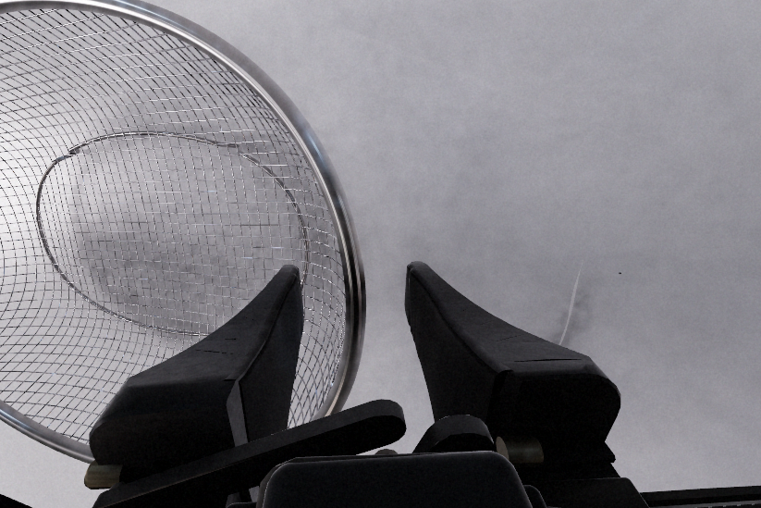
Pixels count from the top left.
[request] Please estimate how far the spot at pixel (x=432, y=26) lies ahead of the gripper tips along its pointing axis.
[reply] approximately 58mm
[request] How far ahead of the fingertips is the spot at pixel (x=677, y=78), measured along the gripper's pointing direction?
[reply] approximately 22mm
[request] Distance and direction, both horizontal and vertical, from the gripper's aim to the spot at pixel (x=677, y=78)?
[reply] 118mm to the right, then 71mm up
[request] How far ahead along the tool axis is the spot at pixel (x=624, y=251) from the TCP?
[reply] approximately 10mm
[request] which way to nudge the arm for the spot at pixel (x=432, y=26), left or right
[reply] right
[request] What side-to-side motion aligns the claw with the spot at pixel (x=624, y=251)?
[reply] 112mm to the right
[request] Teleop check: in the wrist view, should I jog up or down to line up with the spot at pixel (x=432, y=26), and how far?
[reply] 90mm up
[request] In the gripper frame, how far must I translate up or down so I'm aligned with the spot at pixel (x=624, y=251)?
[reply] 6mm up
